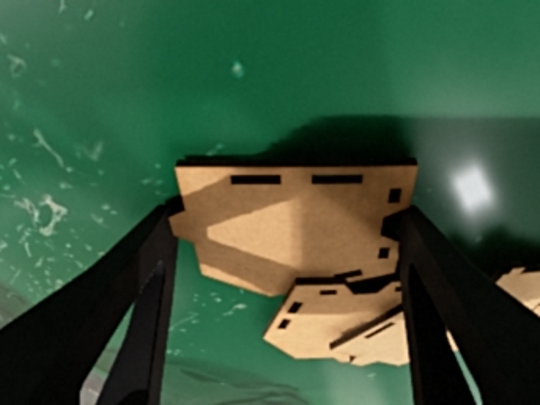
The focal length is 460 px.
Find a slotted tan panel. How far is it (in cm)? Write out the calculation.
Location: (247, 224)
Edge pixels: (171, 228), (382, 226)
Apparent size = √((382 − 171)² + (228 − 226)²) = 211 px
Physical size ≈ 5.4 cm
Distance = focal length × physical size ÷ apparent size = 460 × 5.4 ÷ 211 = 11.8 cm
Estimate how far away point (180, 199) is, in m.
0.115
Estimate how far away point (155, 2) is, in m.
0.084
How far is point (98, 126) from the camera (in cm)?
10.1
